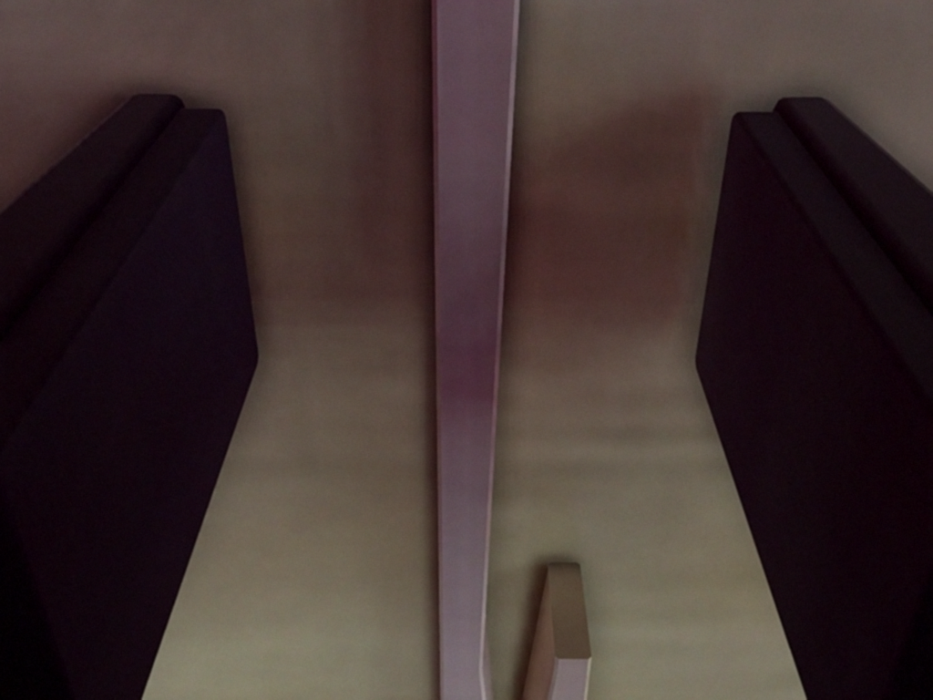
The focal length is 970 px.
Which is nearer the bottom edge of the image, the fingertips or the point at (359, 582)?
The point at (359, 582)
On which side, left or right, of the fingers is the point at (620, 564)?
Right
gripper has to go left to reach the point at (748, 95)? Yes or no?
No
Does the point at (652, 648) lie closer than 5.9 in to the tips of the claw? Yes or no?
Yes
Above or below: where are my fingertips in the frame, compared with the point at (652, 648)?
Above
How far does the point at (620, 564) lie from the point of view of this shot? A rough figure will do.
Roughly 4 in
